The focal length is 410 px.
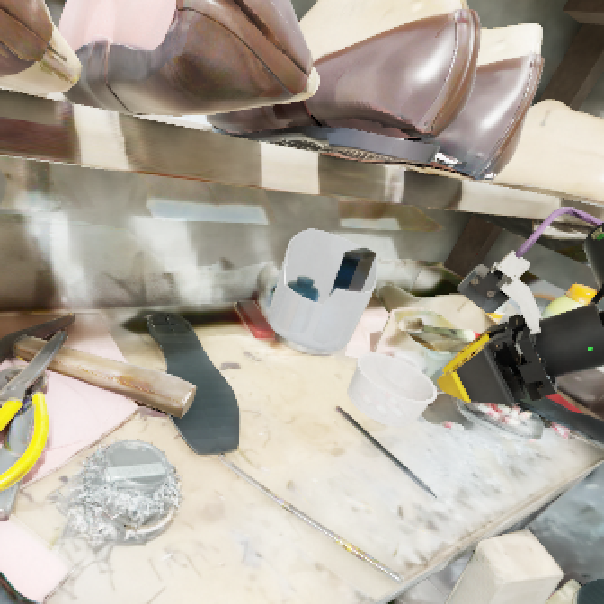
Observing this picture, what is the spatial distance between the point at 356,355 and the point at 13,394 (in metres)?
0.45

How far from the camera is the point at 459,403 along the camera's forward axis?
0.57 m

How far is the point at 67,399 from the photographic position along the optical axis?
13.44 inches

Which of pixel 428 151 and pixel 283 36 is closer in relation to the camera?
pixel 283 36

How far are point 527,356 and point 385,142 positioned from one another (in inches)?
9.78

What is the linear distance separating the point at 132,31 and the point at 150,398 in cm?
27.7

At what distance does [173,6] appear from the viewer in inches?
6.28

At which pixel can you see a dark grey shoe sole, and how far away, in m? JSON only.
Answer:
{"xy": [214, 407], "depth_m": 0.405}

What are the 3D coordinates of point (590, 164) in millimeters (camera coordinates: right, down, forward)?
(290, -126, 536)

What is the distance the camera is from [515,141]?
0.33 metres

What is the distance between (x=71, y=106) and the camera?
0.19 meters

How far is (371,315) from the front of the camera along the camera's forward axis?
76.3 centimetres

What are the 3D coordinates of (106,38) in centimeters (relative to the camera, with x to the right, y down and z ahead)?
(-9.2, -11.4, 20.0)

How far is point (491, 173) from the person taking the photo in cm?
33.2

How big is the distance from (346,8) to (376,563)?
377mm

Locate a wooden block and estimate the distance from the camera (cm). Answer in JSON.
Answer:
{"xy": [489, 595], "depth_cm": 36.6}

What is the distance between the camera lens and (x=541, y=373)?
399mm

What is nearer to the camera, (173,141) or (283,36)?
(283,36)

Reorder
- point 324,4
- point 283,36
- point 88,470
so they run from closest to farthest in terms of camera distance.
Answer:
point 283,36
point 88,470
point 324,4
